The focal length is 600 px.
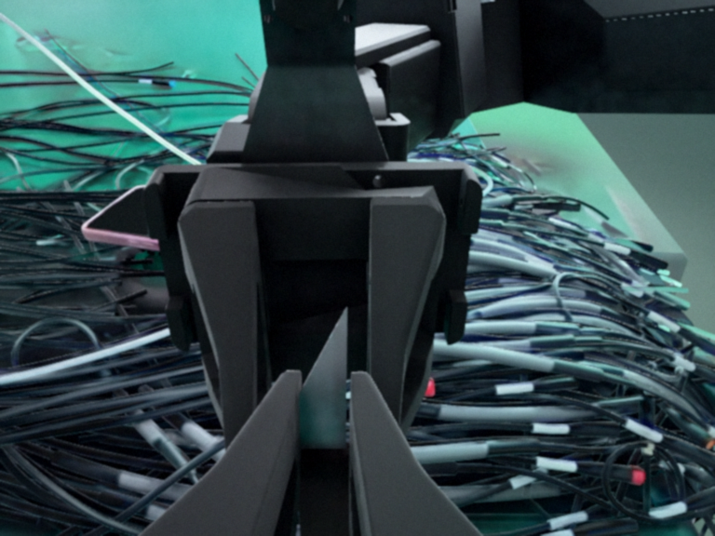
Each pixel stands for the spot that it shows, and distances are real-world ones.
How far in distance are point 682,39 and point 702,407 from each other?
0.223 metres

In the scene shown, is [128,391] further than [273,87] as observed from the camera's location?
Yes

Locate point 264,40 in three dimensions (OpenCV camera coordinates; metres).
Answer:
(-0.025, -0.062, 0.162)

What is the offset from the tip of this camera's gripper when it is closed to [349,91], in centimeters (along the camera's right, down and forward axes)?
(0.3, -7.5, 6.4)

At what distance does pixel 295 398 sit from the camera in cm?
9.4

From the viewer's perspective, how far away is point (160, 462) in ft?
0.995

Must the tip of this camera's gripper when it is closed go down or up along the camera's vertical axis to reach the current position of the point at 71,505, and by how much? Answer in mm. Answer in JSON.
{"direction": "down", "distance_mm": 86}

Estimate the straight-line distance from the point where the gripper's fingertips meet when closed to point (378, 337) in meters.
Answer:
0.028

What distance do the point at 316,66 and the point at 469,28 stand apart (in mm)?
299

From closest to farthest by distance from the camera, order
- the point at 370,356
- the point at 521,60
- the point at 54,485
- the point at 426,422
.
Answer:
the point at 370,356, the point at 54,485, the point at 426,422, the point at 521,60

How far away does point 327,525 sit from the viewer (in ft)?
0.382

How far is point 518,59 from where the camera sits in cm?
49.6

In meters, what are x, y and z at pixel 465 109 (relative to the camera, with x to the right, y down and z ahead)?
(0.078, -0.113, 0.425)

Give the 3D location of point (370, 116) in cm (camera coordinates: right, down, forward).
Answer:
(0.4, -4.5, 17.8)

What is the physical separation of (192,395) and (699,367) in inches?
12.52

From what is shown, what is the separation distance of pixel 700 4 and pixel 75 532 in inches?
17.29

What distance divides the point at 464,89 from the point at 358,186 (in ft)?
0.895

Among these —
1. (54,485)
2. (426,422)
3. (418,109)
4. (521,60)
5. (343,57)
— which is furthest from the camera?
(521,60)

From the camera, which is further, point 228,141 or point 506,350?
point 506,350

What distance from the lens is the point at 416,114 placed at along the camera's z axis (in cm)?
38.1

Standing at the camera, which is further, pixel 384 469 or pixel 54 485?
pixel 54 485

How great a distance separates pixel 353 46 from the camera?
0.539 ft

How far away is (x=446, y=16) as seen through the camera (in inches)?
15.64

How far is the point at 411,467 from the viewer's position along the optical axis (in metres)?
0.074

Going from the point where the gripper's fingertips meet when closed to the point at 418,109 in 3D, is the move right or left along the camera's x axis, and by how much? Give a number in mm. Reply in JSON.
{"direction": "right", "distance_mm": 45}

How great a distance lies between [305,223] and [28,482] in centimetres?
22.5

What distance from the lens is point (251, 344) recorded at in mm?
133
